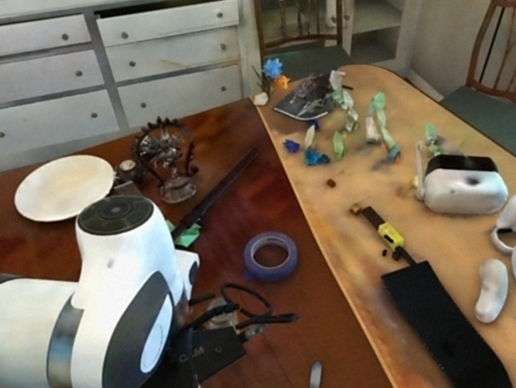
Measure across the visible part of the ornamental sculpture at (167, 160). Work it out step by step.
Real size ≈ 12.6 cm
Opposite edges: (150, 174), (194, 140)
Apparent size = √((194 − 150)² + (174 − 140)²) = 56 px
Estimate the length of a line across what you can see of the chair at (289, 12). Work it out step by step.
Real size ≈ 44.5 cm
Opposite edges: (255, 17), (341, 6)
Apparent size = √((341 − 255)² + (17 − 6)²) = 87 px
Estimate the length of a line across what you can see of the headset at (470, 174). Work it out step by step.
Real size ≈ 18.3 cm
Opposite edges: (417, 172), (500, 176)
Apparent size = √((500 − 417)² + (176 − 172)²) = 83 px
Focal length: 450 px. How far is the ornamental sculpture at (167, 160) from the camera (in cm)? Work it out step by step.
Depth = focal length × real size ÷ apparent size = 450 × 12.6 ÷ 56 = 101.2 cm
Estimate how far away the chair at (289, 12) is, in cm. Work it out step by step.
Depth = focal length × real size ÷ apparent size = 450 × 44.5 ÷ 87 = 230.2 cm
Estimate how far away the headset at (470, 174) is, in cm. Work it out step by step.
Depth = focal length × real size ÷ apparent size = 450 × 18.3 ÷ 83 = 99.2 cm
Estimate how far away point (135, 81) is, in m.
2.22
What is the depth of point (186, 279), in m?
0.53
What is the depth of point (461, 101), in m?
1.93
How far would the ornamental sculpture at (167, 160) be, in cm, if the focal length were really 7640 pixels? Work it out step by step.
Depth = focal length × real size ÷ apparent size = 7640 × 12.6 ÷ 56 = 1719.0 cm
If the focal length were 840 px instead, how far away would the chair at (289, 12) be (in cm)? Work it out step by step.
Depth = focal length × real size ÷ apparent size = 840 × 44.5 ÷ 87 = 429.7 cm
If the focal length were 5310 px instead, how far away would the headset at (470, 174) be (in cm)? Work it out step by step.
Depth = focal length × real size ÷ apparent size = 5310 × 18.3 ÷ 83 = 1170.8 cm
